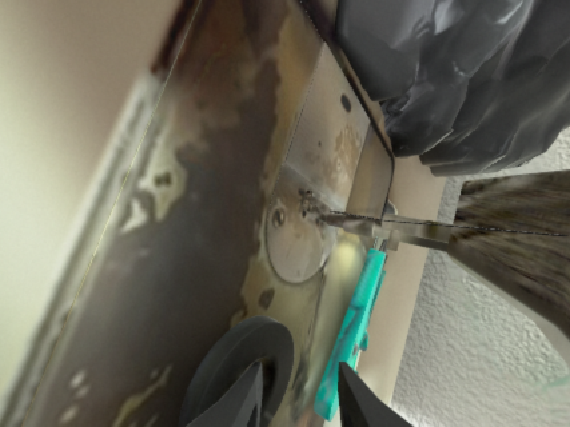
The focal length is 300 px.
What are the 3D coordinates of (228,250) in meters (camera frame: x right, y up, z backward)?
(-0.019, -0.013, -0.106)

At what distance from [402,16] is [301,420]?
225 millimetres

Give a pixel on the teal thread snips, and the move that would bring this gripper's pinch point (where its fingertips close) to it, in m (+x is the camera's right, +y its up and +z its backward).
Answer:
[357,326], offset (0.040, -0.006, -0.067)

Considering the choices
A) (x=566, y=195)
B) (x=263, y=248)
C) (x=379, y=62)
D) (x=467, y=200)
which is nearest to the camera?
(x=566, y=195)

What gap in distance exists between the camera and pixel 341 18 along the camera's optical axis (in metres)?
0.127

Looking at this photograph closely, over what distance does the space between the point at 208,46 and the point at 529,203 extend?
102 millimetres

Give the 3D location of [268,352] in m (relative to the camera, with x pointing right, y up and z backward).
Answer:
(-0.006, -0.056, -0.122)

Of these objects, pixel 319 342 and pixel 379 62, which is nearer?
pixel 379 62

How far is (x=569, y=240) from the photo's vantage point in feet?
0.241

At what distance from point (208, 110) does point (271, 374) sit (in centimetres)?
10.7

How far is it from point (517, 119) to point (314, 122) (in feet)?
0.691

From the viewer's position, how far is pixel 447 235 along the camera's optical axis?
0.346 ft

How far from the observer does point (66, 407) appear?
74 millimetres

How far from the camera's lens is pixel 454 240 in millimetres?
99

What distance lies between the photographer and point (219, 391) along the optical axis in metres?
0.103

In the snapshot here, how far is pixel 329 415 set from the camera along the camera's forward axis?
0.175m

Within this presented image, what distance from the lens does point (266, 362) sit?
12.9 cm

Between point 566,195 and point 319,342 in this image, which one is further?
point 319,342
